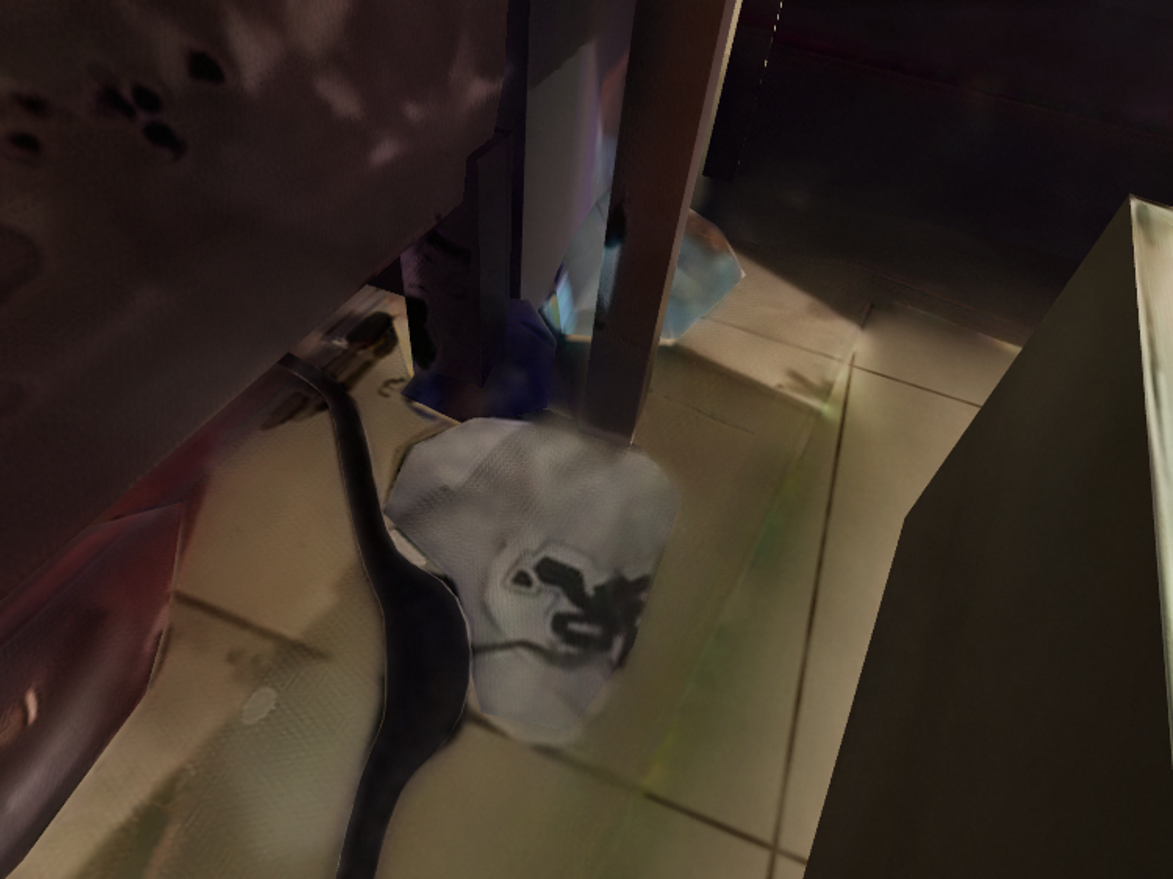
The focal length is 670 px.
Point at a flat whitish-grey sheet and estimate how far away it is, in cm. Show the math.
Position in the image: (504, 496)
Endpoints: (391, 519), (645, 604)
Apparent span = √((645 − 391)² + (604 − 519)²) = 268 px
True span ≈ 16.9 cm
Depth = focal length × true span ÷ apparent span = 670 × 16.9 ÷ 268 = 42.2 cm
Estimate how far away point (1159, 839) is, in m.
0.12
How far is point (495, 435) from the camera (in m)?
0.47
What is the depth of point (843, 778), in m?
0.34
